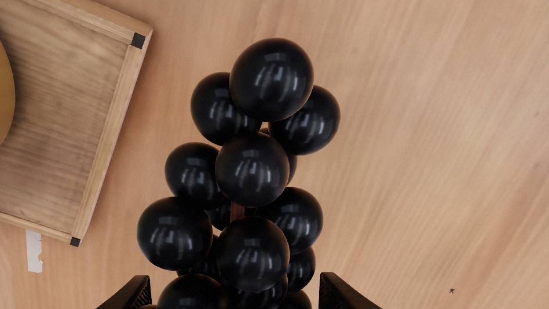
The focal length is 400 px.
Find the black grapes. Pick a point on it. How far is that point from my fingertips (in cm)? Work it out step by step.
Where the fingertips would meet: at (234, 300), depth ≈ 16.1 cm
Black grapes: at (253, 240), depth ≈ 10.1 cm
Forward = object depth − fingertip depth = 10.1 − 16.1 = -6.0 cm
Right of the fingertips ≈ 0.3 cm
Down from the fingertips ≈ -3.5 cm
Distance = √(forward² + right² + down²) = √((-6.0)² + 0.3² + (-3.5)²) = 7.0 cm
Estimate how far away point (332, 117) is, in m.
0.116
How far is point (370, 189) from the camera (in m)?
0.284
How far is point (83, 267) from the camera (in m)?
0.329
